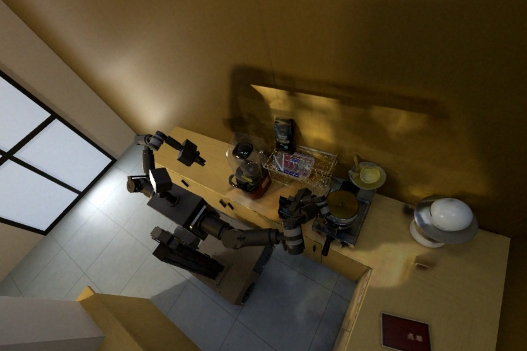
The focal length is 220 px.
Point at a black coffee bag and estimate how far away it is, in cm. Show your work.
Location: (285, 133)
Edges: (283, 119), (286, 153)
Span in pixels = √((286 − 283)² + (153 − 119)²) = 34 px
Actual span ≈ 22.4 cm
Depth = focal length × actual span / span in pixels = 220 × 22.4 / 34 = 144.9 cm
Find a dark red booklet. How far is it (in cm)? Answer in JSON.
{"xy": [420, 341], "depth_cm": 103.0}
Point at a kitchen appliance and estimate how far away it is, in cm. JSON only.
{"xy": [434, 237], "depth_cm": 106.4}
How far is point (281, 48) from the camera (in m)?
0.954
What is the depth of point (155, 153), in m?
2.217
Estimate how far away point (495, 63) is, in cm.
63.5
